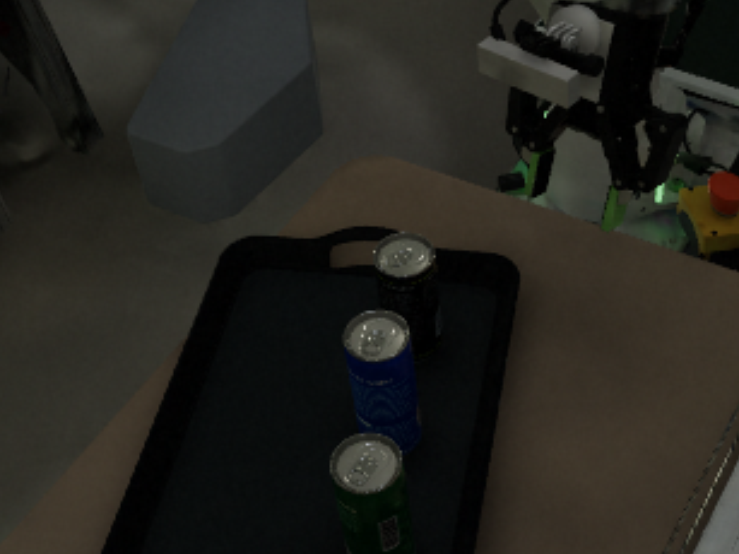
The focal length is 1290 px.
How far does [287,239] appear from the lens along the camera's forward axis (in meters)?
1.240

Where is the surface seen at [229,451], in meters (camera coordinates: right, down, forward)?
(-0.118, 0.147, 1.103)

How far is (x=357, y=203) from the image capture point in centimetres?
130.4

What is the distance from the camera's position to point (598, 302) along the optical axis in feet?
3.868

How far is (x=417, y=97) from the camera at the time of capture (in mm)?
2849

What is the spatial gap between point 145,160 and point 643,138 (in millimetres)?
1417

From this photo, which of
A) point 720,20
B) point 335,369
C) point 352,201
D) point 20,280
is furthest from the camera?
point 20,280

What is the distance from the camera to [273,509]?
41.68 inches

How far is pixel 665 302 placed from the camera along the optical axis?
3.839ft

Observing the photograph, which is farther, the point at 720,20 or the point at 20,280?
the point at 20,280

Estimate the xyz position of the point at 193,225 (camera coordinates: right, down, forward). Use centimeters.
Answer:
(-35.9, -10.7, 265.0)

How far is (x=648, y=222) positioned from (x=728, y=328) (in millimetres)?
303

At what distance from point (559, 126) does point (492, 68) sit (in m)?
0.120

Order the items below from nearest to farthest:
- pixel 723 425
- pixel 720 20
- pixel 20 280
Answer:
pixel 723 425 → pixel 720 20 → pixel 20 280

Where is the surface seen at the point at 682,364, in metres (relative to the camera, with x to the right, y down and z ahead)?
(0.273, 0.076, 1.119)

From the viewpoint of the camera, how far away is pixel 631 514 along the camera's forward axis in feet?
3.356

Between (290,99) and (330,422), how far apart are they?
62.97 inches

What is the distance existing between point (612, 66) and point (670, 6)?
2.27 inches

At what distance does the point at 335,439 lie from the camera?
110.0 cm

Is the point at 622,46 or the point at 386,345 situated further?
the point at 386,345

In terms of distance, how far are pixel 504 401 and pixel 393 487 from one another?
227mm

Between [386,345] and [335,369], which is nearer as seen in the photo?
[386,345]

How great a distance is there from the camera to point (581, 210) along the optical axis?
143.1 cm
